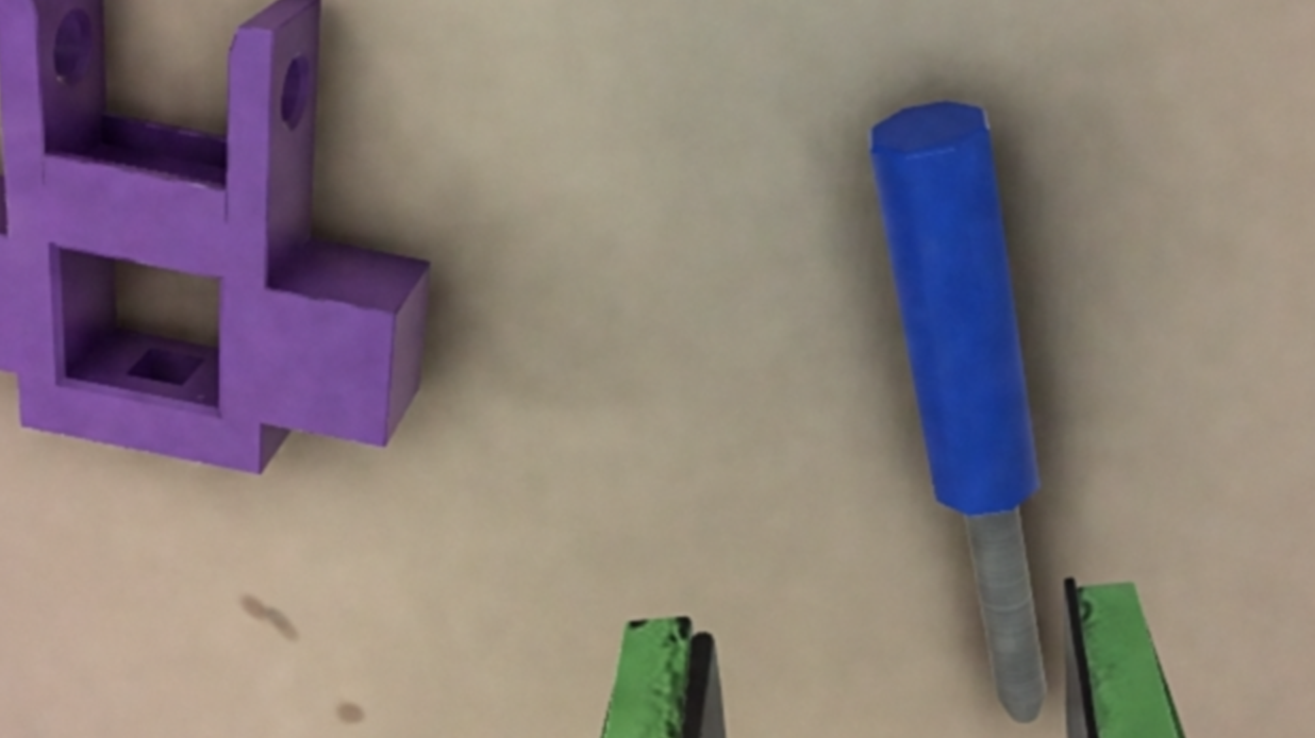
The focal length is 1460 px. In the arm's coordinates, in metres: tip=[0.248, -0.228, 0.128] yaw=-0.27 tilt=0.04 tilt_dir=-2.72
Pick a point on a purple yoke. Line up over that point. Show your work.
Purple yoke: at (47, 230)
Going straight down, the gripper lands at: (889, 372)
Error right in the picture ≈ -0.110 m
Error up in the picture ≈ 0.043 m
Picture right, in the arm's axes = (cos(yaw), sin(yaw)) = (cos(-0.27), sin(-0.27)) = (0.964, -0.267)
Picture up, in the arm's axes = (-sin(yaw), cos(yaw)) = (0.267, 0.964)
Move = error right × picture right + error up × picture up = -0.110 × (0.964, -0.267) + 0.043 × (0.267, 0.964) = (-0.095, 0.071) m
Goal = tip + move = (0.248, -0.228) + (-0.095, 0.071) = (0.153, -0.157) m
Distance to move = √((-0.095)² + 0.071²) = 0.119 m
Lined up to begin with (within 0.02 m)? 0.119 ≥ 0.02, so no
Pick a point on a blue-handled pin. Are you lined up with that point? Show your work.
Blue-handled pin: at (956, 160)
Going straight down, the gripper lands at: (889, 372)
Error right in the picture ≈ 0.012 m
Error up in the picture ≈ 0.040 m
Picture right, in the arm's axes = (cos(yaw), sin(yaw)) = (cos(-0.27), sin(-0.27)) = (0.964, -0.267)
Picture up, in the arm's axes = (-sin(yaw), cos(yaw)) = (0.267, 0.964)
Move = error right × picture right + error up × picture up = 0.012 × (0.964, -0.267) + 0.040 × (0.267, 0.964) = (0.022, 0.035) m
Goal = tip + move = (0.248, -0.228) + (0.022, 0.035) = (0.270, -0.193) m
Distance to move = √(0.022² + 0.035²) = 0.041 m
Lined up (within 0.02 m)? 0.041 ≥ 0.02, so no
